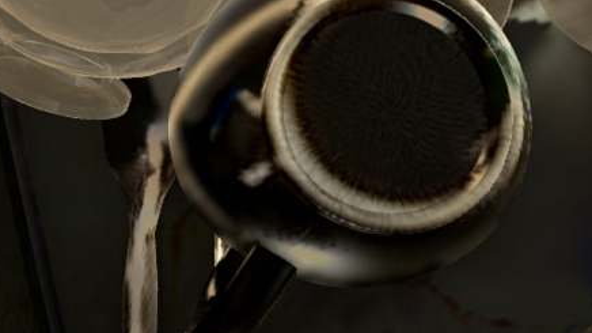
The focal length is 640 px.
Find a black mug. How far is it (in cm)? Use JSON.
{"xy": [394, 133], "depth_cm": 12.3}
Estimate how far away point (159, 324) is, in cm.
18.8
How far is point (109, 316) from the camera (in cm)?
18.8
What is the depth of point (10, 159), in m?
0.18
